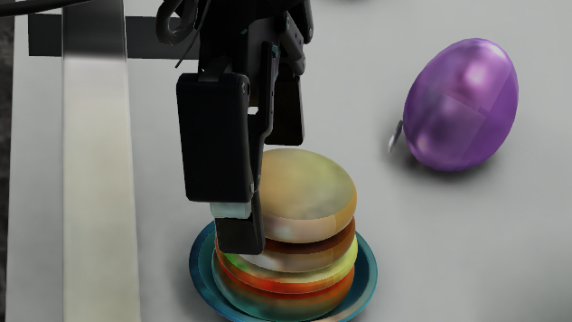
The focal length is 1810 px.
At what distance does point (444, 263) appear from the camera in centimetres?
93.6

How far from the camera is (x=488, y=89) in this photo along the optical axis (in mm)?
972

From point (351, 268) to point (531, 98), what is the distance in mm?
231

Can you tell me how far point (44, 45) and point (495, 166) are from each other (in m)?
0.27

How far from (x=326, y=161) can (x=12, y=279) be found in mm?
165

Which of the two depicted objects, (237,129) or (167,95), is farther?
(167,95)

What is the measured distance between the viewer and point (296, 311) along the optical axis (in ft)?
2.84

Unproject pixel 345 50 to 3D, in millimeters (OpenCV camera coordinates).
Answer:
(36, -67, 1093)

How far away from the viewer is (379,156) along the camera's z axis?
39.63 inches

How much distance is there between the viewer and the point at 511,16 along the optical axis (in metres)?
1.15

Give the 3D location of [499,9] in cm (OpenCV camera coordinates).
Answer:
(13.6, -9.7, 115.1)

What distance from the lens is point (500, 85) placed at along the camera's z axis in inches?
38.43

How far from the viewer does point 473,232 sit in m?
0.96

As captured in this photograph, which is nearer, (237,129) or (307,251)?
(237,129)

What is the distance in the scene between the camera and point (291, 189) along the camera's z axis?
0.86 m

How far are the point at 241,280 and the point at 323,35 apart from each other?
0.910 ft

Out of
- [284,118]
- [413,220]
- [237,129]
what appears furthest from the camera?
[413,220]

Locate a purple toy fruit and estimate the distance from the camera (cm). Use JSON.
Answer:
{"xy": [440, 118], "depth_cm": 97.1}
